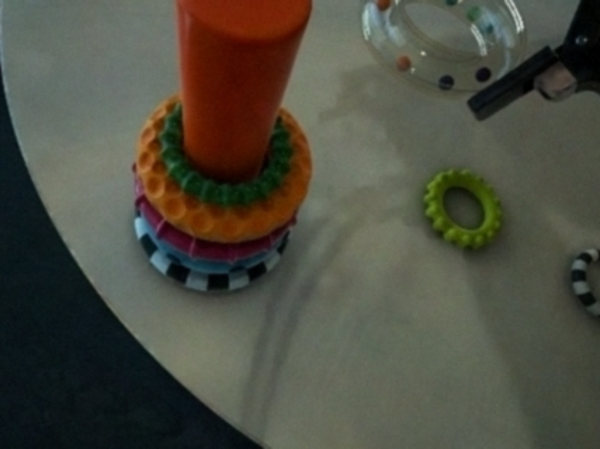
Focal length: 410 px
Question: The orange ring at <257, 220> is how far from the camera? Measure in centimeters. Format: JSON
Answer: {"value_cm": 19.4}

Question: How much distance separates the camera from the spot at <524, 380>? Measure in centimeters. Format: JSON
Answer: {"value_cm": 30.6}

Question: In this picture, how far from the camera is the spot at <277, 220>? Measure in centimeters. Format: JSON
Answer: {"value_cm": 19.8}

